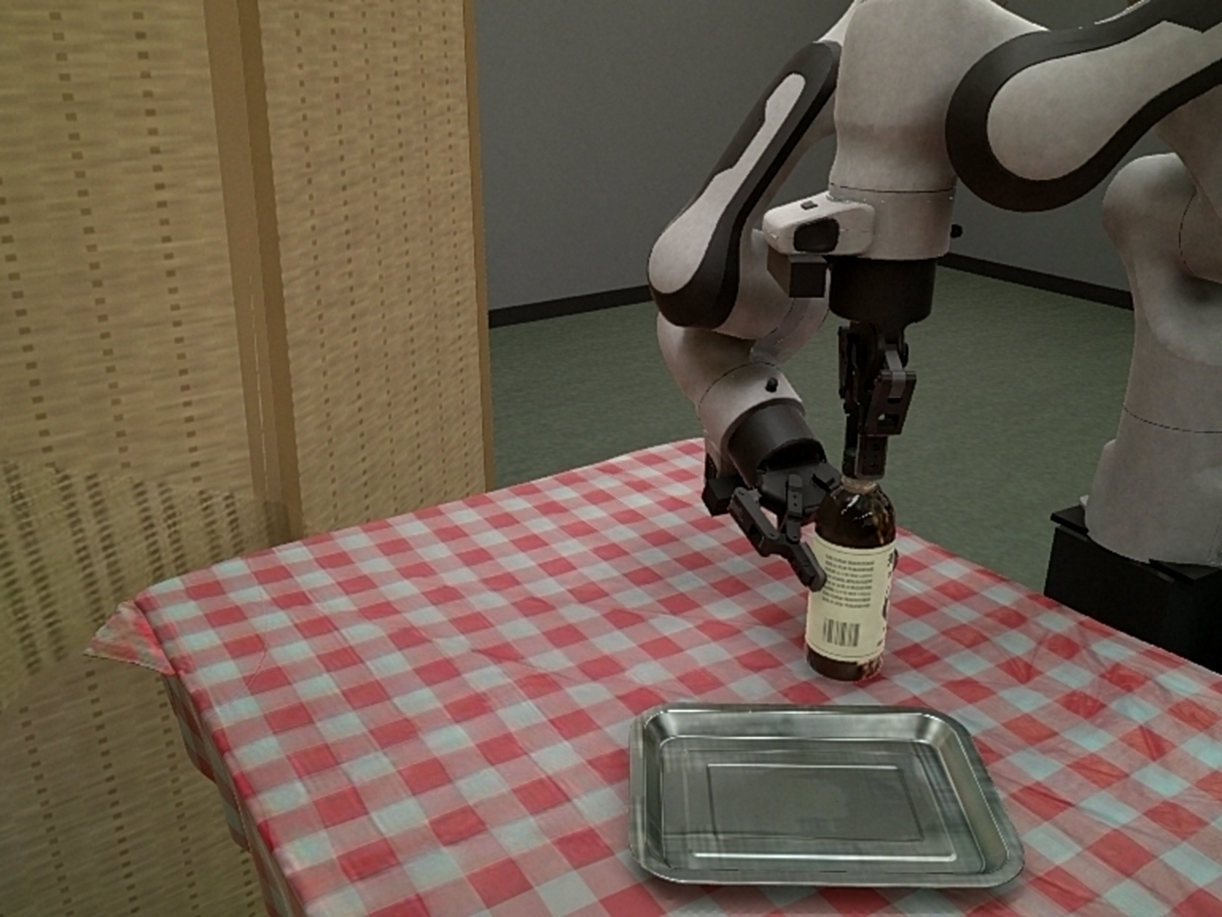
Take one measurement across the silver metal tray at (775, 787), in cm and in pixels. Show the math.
Real size ~ 25.4 cm
Opposite edges: (628, 792), (1000, 798)
Size in pixels = sqrt((1000 - 628)**2 + (798 - 792)**2) = 372 px
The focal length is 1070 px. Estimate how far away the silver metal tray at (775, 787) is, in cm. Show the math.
Depth = focal length * real size / size in pixels = 1070 * 25.4 / 372 = 73.1 cm
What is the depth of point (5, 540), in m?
1.047
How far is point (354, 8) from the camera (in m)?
1.223
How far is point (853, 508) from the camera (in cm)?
83.4
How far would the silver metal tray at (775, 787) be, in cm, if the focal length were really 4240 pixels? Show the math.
Depth = focal length * real size / size in pixels = 4240 * 25.4 / 372 = 289.5 cm
